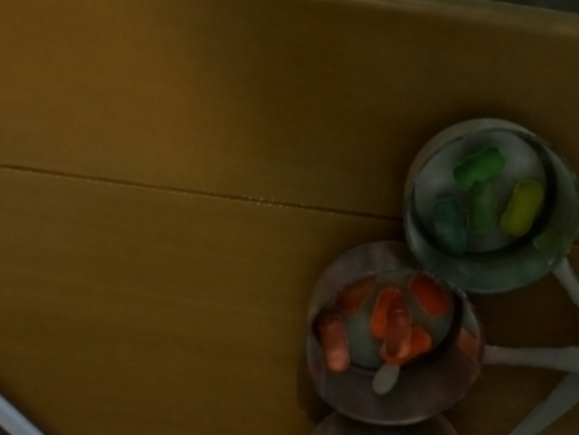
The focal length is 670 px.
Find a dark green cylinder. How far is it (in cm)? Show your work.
Location: (455, 238)
Edge pixels: (444, 198), (454, 256)
Size in pixels = √((454 - 444)² + (256 - 198)²) = 59 px
Real size ≈ 2.4 cm
Depth = focal length · real size / size in pixels = 670 · 2.4 / 59 = 27.3 cm
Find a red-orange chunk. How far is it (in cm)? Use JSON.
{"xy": [419, 286], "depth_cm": 27.6}
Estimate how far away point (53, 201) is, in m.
0.272
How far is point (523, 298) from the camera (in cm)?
28.9
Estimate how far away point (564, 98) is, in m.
0.257
